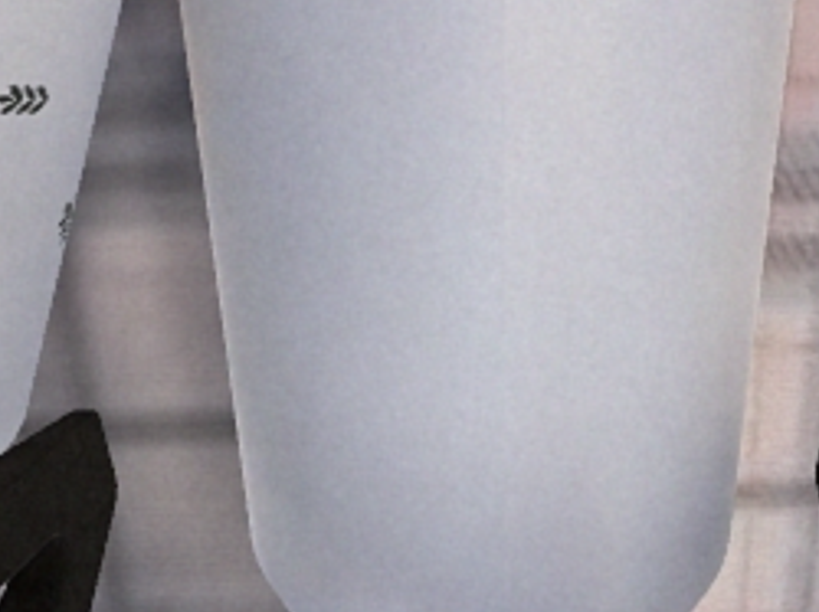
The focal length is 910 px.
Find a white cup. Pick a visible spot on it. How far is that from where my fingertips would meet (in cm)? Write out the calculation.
Where the fingertips would meet: pixel (463, 440), depth ≈ 11.4 cm
White cup: pixel (388, 80), depth ≈ 7.9 cm
Forward = object depth - fingertip depth = 7.9 - 11.4 = -3.5 cm
Right of the fingertips ≈ -0.7 cm
Down from the fingertips ≈ -3.9 cm
Distance = √(forward² + right² + down²) = √((-3.5)² + (-0.7)² + (-3.9)²) = 5.3 cm
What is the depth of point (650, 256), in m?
0.087
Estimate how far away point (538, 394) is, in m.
0.089
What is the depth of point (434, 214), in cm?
8.3
